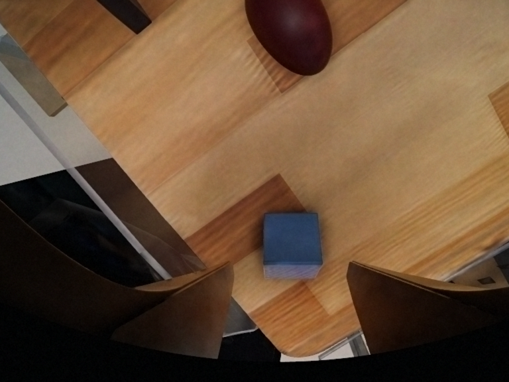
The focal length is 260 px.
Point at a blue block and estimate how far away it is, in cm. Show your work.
Position in the image: (293, 231)
Edges: (292, 213), (292, 278)
Span in pixels = 278 - 213 = 65 px
Physical span ~ 3.7 cm
Distance = focal length * physical span / span in pixels = 260 * 3.7 / 65 = 14.8 cm
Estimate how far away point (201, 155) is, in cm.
13.7
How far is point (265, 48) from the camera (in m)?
0.12
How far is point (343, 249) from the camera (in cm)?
15.0
